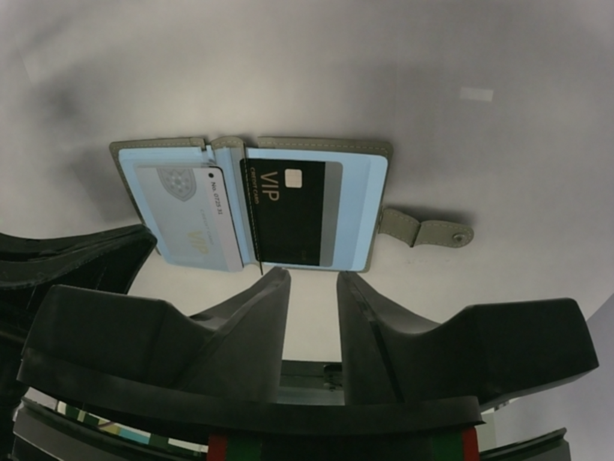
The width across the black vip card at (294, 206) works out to 45 mm.
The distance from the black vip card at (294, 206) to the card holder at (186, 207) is 63 mm.
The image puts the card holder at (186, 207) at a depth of 169 mm.
